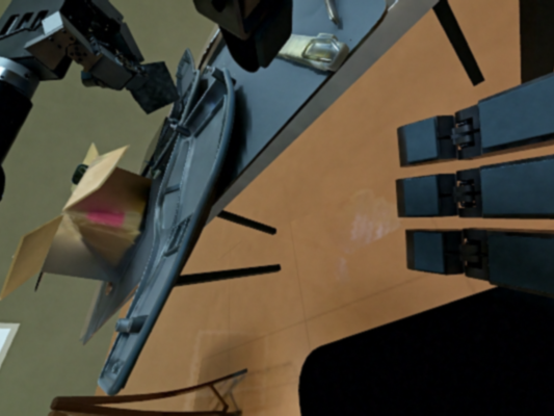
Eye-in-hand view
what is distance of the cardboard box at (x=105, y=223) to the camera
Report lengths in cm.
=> 41.4 cm
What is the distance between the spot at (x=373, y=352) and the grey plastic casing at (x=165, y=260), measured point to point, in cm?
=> 34.4 cm
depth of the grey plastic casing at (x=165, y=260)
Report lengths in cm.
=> 26.1 cm
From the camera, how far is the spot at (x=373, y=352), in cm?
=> 39.1 cm
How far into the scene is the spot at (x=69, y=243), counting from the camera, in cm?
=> 41.5 cm
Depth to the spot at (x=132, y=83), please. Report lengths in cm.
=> 39.2 cm
